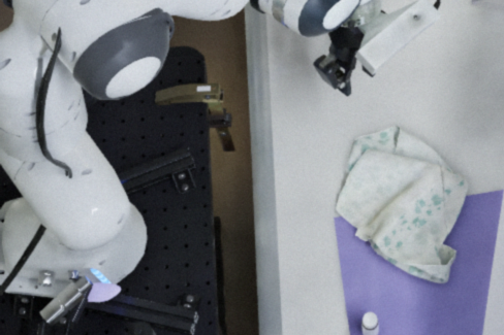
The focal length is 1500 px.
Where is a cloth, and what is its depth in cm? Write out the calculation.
Pixel: (414, 230)
Opposite edges: (388, 261), (417, 138)
Size in the image = sqrt((417 - 388)**2 + (261 - 138)**2) = 126 px
Real size ~ 19.9 cm
Depth = focal length * real size / size in the image = 1500 * 19.9 / 126 = 236.9 cm
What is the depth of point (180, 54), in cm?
238.2
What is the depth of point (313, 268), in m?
2.252
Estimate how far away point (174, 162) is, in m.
2.267
